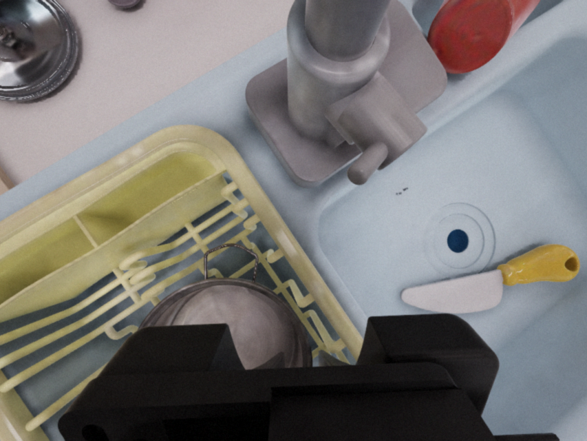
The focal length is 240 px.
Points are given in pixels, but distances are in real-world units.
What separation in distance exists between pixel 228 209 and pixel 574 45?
228 millimetres

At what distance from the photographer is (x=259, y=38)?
0.720ft

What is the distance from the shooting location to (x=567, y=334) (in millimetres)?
155

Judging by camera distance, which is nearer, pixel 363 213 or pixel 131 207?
pixel 131 207

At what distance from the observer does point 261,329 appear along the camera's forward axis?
164 millimetres

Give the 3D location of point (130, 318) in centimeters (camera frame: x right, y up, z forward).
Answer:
(-11.3, -6.8, 17.0)

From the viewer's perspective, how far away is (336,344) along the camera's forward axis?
110 millimetres

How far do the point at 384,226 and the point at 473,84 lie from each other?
0.320 feet

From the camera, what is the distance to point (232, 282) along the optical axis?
139 mm

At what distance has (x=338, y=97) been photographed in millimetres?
68

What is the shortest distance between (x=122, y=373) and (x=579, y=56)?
26.0cm

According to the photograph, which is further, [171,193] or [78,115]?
[78,115]

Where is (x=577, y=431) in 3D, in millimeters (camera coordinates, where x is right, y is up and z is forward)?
(146, -108, 121)

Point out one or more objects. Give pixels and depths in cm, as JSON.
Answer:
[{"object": "knife", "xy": [543, 265], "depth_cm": 16.9}, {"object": "yellow dish rack", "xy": [94, 238], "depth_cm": 10.6}, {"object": "grey faucet", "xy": [360, 93], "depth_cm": 6.5}]

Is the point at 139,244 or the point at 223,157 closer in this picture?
the point at 223,157

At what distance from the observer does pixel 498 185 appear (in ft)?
0.617

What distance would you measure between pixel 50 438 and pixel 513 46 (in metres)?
0.290

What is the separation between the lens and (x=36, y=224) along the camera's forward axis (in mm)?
103
